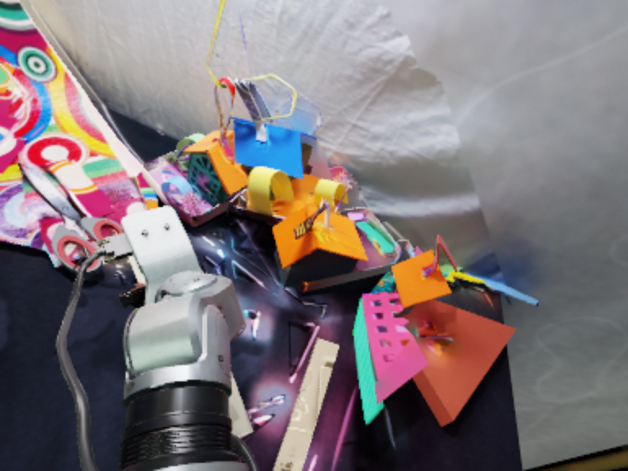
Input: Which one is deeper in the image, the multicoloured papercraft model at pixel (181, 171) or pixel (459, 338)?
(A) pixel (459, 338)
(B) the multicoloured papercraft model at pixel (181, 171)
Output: (B) the multicoloured papercraft model at pixel (181, 171)
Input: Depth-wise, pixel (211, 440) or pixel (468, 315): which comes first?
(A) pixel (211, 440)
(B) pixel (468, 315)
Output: (A) pixel (211, 440)
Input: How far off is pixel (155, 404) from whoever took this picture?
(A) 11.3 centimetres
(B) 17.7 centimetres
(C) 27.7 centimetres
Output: (B) 17.7 centimetres
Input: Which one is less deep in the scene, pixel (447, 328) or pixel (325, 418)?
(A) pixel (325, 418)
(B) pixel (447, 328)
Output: (A) pixel (325, 418)
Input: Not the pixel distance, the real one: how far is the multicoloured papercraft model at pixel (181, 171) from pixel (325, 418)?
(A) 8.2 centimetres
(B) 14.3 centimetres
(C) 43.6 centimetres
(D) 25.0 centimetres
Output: (C) 43.6 centimetres
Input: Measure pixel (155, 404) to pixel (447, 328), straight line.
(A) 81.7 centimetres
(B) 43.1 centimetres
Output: (B) 43.1 centimetres
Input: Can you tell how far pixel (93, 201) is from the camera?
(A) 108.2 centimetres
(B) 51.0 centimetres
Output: (B) 51.0 centimetres
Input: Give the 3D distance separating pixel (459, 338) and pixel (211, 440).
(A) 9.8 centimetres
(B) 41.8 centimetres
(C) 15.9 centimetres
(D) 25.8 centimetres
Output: (B) 41.8 centimetres
